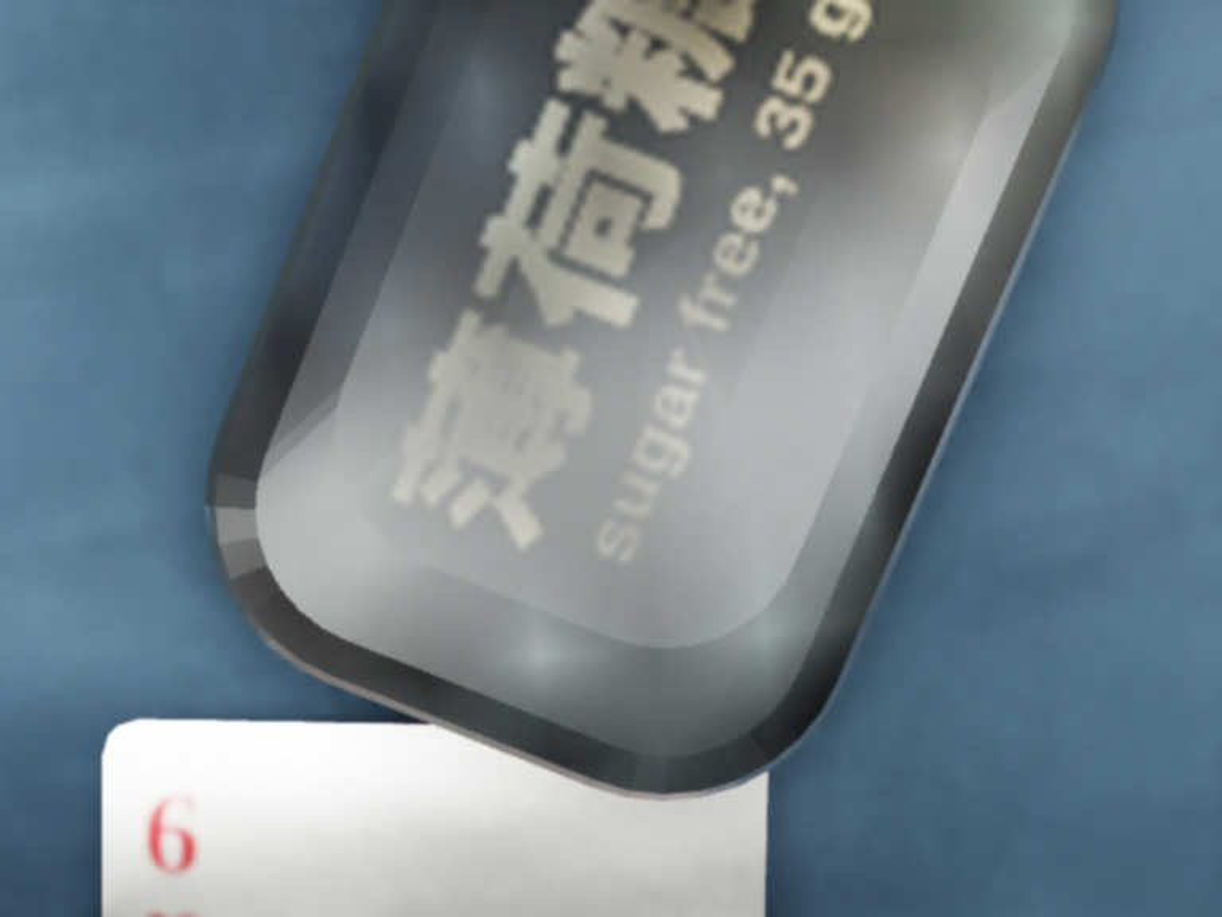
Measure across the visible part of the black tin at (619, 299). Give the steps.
Real size ≈ 4.8 cm
Endpoints: (315, 179), (951, 431)
Size in pixels = sqrt((951 - 315)^2 + (431 - 179)^2) = 684 px
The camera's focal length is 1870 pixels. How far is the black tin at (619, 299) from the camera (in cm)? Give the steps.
Depth = focal length * real size / size in pixels = 1870 * 4.8 / 684 = 13.1 cm
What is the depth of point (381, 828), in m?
0.159
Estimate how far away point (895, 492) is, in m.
0.131
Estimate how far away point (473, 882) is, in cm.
15.9
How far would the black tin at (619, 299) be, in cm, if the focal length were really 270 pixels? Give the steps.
Depth = focal length * real size / size in pixels = 270 * 4.8 / 684 = 1.9 cm
